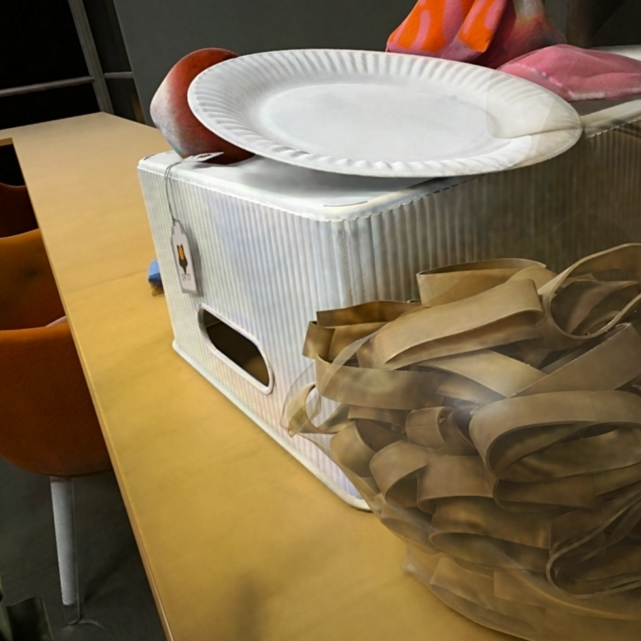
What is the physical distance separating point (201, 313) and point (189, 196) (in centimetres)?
9.3

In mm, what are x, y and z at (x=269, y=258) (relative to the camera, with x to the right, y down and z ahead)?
(-26, -32, 297)

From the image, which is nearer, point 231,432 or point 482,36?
point 231,432

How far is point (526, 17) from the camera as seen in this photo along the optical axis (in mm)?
423

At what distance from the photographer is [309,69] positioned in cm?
40.4

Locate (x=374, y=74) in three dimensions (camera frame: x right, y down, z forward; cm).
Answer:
(3.9, -17.8, 41.3)

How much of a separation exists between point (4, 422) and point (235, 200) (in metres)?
0.79

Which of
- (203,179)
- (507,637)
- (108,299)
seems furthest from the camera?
(108,299)

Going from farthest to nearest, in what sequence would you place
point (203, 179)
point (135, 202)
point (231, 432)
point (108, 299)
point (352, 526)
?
point (135, 202) → point (108, 299) → point (231, 432) → point (203, 179) → point (352, 526)

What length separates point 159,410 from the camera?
1.373 feet

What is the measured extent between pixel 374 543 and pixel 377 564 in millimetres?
12

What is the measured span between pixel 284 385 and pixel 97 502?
50.19 inches

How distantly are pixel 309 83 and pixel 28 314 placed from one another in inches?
45.21

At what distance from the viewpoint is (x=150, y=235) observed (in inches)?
32.60

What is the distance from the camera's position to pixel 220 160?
1.307 feet

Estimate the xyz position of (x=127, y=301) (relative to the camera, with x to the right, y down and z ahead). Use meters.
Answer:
(-0.206, -0.020, 0.613)

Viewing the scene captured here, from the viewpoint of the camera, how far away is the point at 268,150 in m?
0.27

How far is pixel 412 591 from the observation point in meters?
0.26

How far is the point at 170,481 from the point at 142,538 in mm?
43

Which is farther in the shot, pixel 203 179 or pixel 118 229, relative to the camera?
pixel 118 229

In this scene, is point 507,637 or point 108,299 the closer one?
point 507,637

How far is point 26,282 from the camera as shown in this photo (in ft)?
4.32

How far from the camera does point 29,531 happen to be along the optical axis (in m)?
1.36
